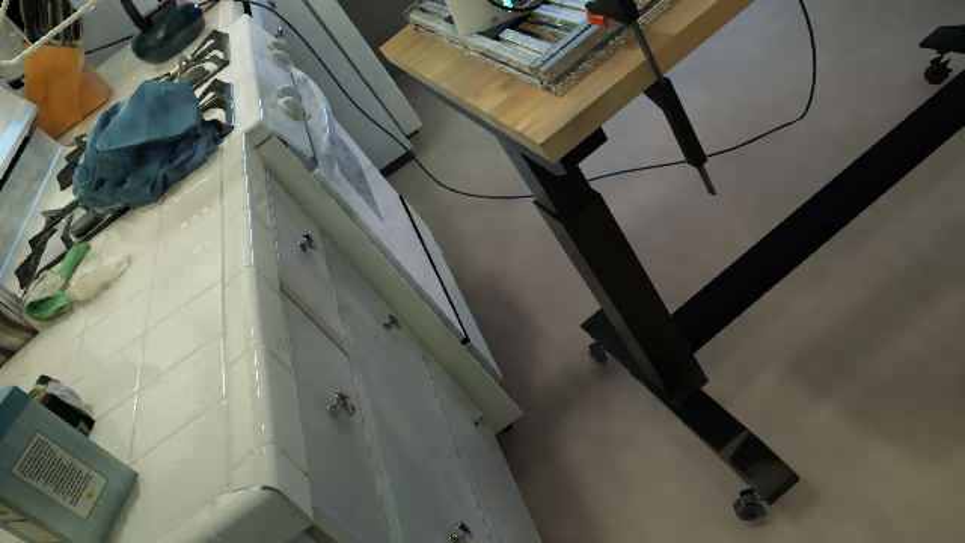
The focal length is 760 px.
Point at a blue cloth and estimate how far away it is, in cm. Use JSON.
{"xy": [122, 156], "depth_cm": 118.9}
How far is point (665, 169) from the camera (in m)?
2.122
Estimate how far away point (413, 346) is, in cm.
141.8
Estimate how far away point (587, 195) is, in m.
1.160
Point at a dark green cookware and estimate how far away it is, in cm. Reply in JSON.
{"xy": [156, 41], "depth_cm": 185.2}
